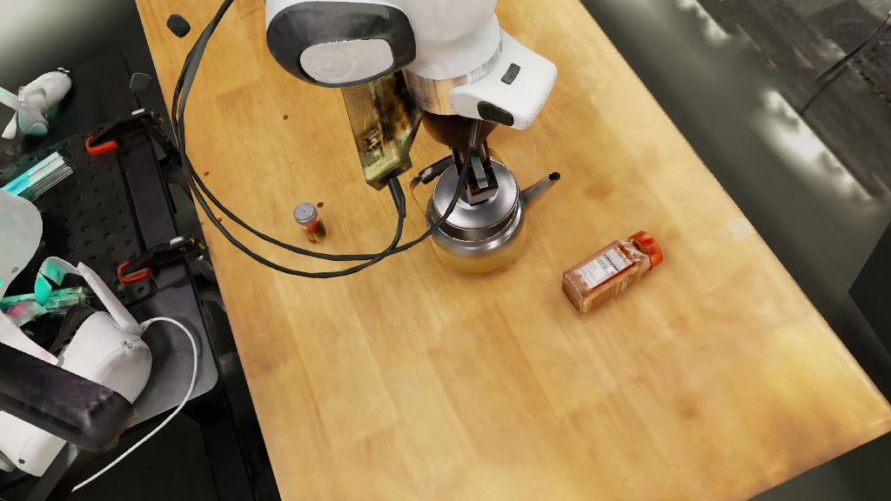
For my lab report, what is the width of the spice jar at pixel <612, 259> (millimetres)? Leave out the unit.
53

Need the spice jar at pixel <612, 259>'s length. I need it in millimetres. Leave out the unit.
100

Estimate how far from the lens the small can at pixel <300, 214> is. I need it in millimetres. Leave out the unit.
867

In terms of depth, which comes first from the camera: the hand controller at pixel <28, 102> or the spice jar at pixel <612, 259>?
spice jar

